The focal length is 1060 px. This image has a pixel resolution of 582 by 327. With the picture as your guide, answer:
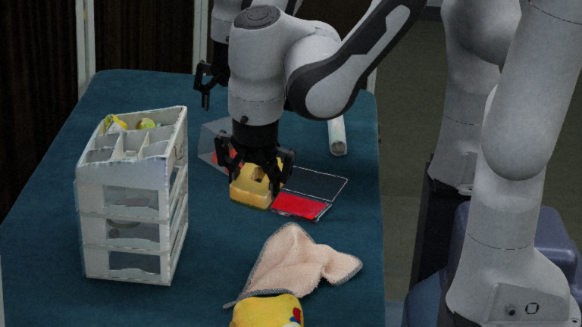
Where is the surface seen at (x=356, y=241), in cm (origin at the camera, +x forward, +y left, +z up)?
(197.3, -12.2, -14.5)

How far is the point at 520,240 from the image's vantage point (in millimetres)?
1680

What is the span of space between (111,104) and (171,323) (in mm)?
914

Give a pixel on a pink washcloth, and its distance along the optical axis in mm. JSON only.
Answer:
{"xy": [332, 265], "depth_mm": 1866}

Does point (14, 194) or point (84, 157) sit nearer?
point (84, 157)

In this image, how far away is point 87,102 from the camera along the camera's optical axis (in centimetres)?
248.3

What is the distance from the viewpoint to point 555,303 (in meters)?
1.723

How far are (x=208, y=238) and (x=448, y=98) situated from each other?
0.579 metres

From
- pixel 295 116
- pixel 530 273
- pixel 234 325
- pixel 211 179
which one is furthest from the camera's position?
pixel 295 116

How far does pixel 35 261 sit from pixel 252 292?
0.390 metres

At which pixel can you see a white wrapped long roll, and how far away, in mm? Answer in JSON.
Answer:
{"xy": [340, 141], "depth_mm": 2288}

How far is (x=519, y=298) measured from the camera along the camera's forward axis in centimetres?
171.1

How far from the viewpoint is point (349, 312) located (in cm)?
175.6

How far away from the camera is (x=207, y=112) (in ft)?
8.125

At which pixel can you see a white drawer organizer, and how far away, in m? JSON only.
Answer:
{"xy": [124, 248], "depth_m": 1.764}

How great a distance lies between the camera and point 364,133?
2.425m

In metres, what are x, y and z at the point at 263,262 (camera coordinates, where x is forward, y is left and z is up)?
(1.870, 0.049, -0.174)

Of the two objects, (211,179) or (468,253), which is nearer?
(468,253)

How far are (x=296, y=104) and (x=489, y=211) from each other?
36.2cm

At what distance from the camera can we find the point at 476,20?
2013 mm
